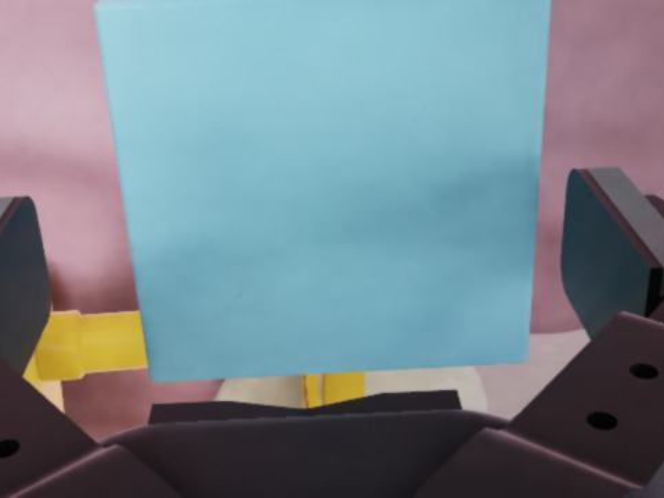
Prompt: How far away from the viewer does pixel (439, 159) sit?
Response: Pixel (439, 159) sits about 15 centimetres away.

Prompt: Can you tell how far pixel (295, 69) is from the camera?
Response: Looks like 15 centimetres.

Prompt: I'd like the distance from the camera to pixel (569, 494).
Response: About 7 centimetres from the camera.

